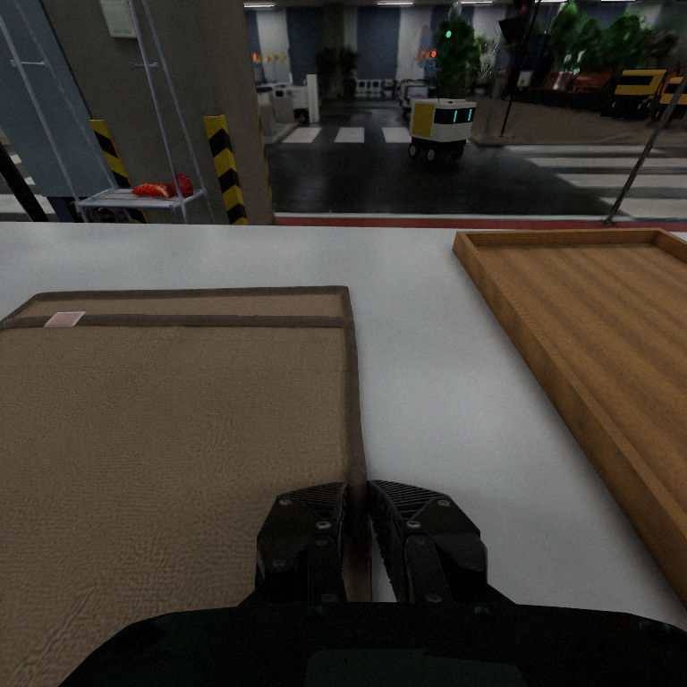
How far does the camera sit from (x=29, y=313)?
1.000ft

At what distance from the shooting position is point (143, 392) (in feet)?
0.751

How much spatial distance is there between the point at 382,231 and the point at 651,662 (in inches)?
18.32

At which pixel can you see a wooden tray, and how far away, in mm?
[496,237], 391 mm

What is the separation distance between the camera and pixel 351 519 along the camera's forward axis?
0.511 ft

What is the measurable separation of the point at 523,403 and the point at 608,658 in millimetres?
212

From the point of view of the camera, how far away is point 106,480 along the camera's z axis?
0.180 metres

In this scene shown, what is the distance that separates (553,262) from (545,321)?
128 millimetres

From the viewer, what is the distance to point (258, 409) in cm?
21.7

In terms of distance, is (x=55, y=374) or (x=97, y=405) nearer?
(x=97, y=405)

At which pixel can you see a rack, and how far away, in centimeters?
[130,204], 157.2 centimeters

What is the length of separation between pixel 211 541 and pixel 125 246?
1.373ft

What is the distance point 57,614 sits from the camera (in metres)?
0.137

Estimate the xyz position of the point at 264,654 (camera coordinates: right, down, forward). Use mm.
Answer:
(-10, 38, 38)

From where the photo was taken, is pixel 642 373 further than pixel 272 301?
No

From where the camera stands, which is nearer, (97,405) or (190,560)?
(190,560)

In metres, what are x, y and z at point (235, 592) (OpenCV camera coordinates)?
(-0.049, 0.112, 0.141)

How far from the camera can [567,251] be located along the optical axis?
1.269 feet

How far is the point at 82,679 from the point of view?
3.5 centimetres
